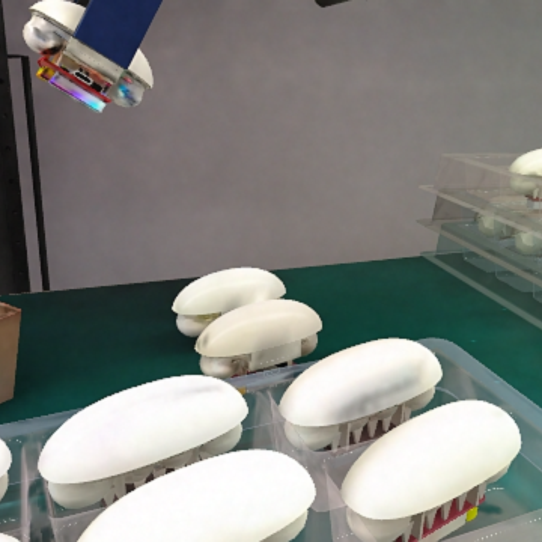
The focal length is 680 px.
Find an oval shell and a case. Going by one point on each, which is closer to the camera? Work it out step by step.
Oval shell: pixel (274, 322), depth ≈ 29.2 cm
Case: pixel (416, 464), depth ≈ 17.1 cm
Depths: 17.1 < 29.2
Answer: case
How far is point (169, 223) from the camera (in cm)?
118.4
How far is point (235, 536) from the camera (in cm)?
15.6
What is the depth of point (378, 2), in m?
1.205
